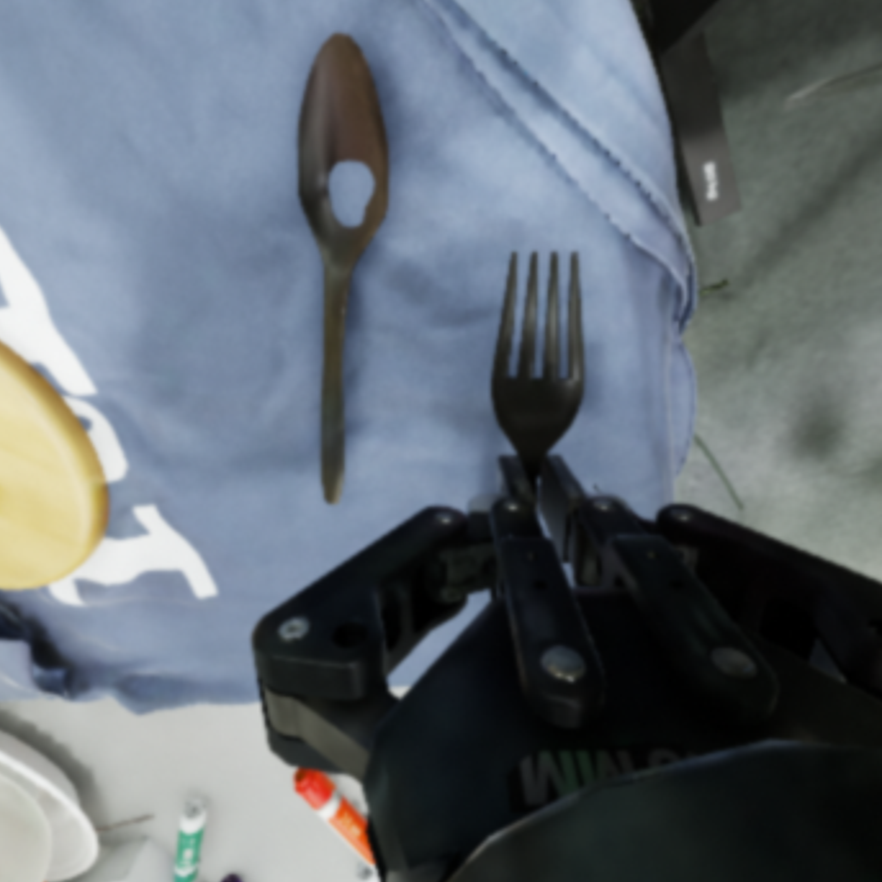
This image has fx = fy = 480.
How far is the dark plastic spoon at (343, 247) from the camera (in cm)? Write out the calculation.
Physical size: about 16.6 cm
Edge pixels: (343, 33), (343, 483)
Apparent size = 483 - 33 = 450 px
Distance from the camera = focal length * physical size / apparent size = 480 * 16.6 / 450 = 17.7 cm
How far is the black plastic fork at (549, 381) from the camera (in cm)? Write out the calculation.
Physical size: about 2.8 cm
Edge pixels: (491, 381), (583, 381)
Apparent size = 583 - 491 = 92 px
Distance from the camera = focal length * physical size / apparent size = 480 * 2.8 / 92 = 14.6 cm
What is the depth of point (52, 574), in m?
0.262
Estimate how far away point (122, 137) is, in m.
0.175
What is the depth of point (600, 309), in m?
0.181
